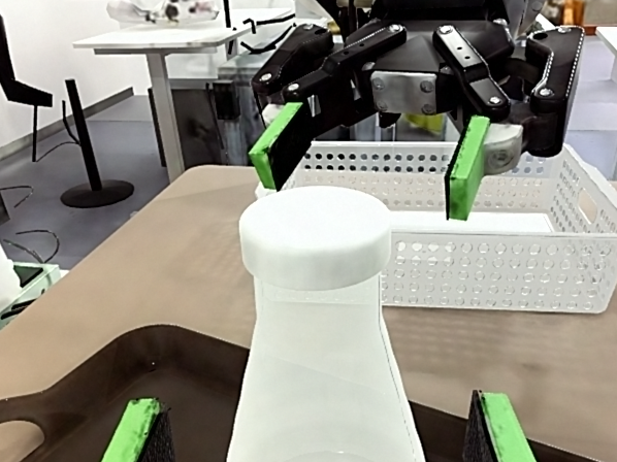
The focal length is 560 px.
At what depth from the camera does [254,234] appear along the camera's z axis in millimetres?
182

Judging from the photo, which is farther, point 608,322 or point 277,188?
point 608,322

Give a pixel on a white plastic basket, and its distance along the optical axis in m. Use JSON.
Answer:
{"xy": [426, 254], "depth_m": 0.420}

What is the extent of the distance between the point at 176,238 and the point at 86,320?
15.2 centimetres

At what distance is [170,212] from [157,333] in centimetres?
27.3

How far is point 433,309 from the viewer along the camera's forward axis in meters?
0.45

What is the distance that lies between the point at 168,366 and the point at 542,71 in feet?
0.96

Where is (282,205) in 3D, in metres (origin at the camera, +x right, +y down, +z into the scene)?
(-0.009, -0.009, 0.201)

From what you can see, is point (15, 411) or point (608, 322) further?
point (608, 322)

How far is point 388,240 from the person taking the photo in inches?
7.40

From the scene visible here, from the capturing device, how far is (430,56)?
0.26m

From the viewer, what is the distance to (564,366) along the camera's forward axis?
0.38m

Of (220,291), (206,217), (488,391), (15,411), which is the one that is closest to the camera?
(15,411)

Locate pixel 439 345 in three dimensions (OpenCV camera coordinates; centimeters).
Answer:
(9.6, 8.5, 40.4)

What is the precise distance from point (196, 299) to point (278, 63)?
252mm

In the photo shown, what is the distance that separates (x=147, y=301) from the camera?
0.48 meters

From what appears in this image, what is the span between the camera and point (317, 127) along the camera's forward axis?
0.28 meters

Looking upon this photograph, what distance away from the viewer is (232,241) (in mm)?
572
